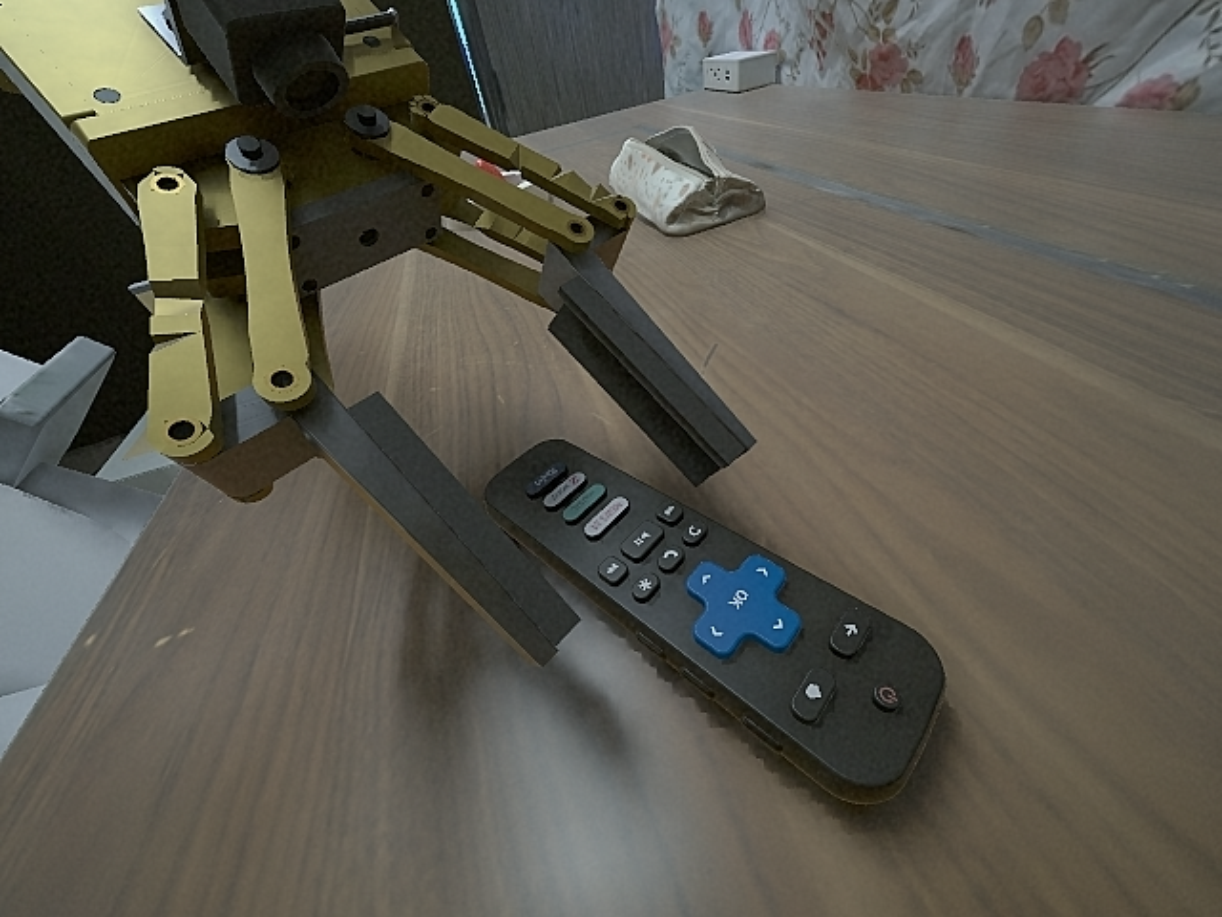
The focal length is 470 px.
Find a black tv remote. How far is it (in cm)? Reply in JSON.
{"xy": [734, 623], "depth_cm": 11.2}
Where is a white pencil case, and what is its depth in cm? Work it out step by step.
Location: (665, 201)
Edge pixels: (648, 225), (715, 152)
Apparent size = sqrt((715 - 648)**2 + (225 - 152)**2) = 99 px
Actual size ~ 7.9 cm
Distance from the camera = focal length * actual size / apparent size = 470 * 7.9 / 99 = 37.5 cm
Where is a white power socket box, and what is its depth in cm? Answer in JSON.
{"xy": [730, 81], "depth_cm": 80.4}
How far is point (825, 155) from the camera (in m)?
0.449
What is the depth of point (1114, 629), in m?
0.116
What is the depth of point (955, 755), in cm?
10.4
